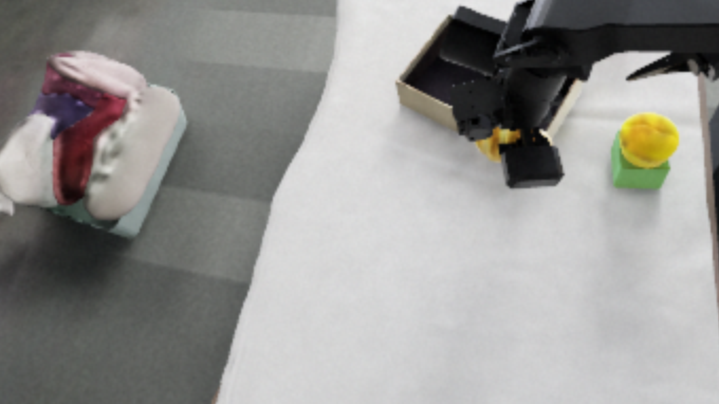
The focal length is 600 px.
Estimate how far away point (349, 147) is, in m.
0.967
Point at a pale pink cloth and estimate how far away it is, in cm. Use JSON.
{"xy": [106, 81], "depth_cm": 191.5}
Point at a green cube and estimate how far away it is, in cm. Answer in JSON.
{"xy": [650, 178], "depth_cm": 80.5}
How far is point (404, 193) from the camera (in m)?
0.903
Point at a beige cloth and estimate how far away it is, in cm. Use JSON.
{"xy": [117, 174], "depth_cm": 171.7}
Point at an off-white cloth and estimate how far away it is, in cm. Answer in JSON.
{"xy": [20, 170], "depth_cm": 182.0}
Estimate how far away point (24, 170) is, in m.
1.819
